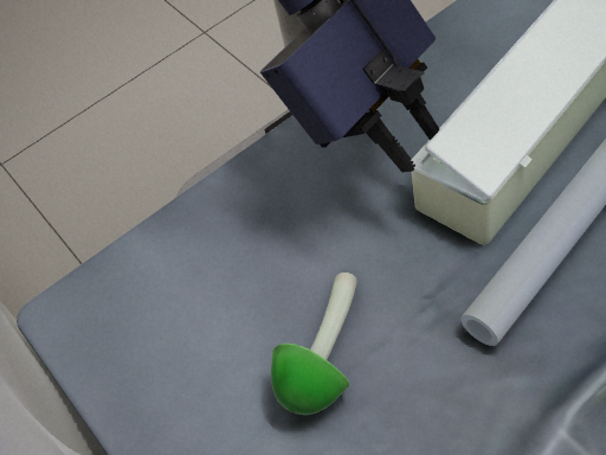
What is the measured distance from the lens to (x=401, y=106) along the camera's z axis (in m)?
1.01

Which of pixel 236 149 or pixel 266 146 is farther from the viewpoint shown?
pixel 236 149

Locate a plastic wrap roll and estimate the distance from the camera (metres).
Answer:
[566,211], 0.838 metres

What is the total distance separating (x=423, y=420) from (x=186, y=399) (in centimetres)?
22.0

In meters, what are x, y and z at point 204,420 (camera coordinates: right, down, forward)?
(-0.091, 0.176, 0.818)

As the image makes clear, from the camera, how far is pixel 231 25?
7.455ft

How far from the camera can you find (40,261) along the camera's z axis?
192.2cm

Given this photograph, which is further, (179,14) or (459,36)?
(179,14)

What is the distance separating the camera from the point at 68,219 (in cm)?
197.8

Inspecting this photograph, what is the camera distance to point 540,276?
0.81 meters

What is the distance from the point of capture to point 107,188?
2.01m

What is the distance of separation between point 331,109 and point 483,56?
33.4 centimetres

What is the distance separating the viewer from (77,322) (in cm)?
90.5

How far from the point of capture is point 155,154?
6.729ft

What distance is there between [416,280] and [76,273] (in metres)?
0.36

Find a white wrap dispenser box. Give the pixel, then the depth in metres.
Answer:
(513, 111), 0.849 metres

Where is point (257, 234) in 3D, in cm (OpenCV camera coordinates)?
(-4.8, 0.7, 93.3)

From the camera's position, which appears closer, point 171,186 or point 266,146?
point 266,146

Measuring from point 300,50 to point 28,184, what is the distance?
1453mm
